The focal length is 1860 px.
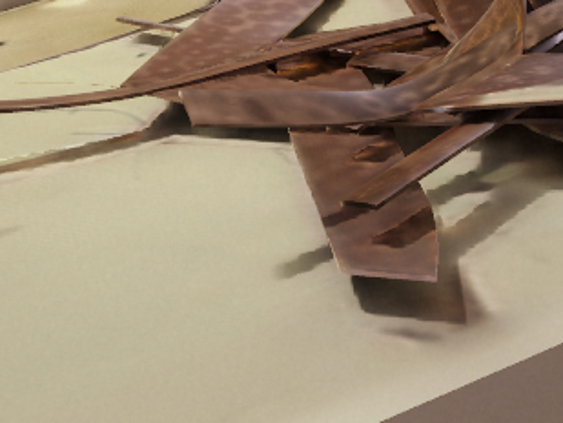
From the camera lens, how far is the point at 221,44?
55.1 cm

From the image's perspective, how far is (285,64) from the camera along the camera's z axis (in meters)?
0.55

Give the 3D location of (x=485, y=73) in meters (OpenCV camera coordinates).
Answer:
(0.051, -0.034, 0.463)

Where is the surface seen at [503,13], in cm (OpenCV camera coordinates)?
(5.8, -5.2, 48.7)

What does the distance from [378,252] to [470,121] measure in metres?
0.06

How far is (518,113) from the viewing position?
0.46m

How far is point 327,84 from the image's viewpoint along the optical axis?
0.53 meters

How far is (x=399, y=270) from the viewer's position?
398mm

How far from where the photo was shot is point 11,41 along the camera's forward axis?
622 millimetres

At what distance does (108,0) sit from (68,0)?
16 mm

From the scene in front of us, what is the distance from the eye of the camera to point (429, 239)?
41.5 centimetres

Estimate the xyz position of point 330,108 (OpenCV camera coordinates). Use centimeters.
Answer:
(1.2, -2.5, 44.3)

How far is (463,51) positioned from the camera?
1.586ft

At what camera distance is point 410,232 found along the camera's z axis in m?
0.42
